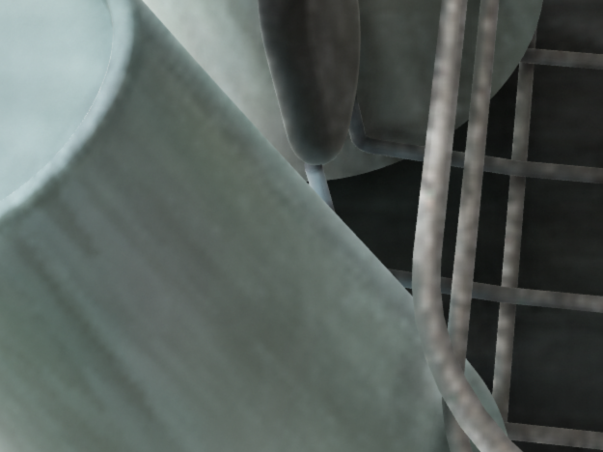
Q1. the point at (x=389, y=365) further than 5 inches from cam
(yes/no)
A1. yes

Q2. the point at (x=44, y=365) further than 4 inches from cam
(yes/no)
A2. yes

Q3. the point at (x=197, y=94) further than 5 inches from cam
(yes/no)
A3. yes

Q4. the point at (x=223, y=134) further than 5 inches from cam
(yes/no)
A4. yes

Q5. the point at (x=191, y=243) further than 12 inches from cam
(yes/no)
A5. no

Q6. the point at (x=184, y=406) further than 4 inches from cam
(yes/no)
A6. yes

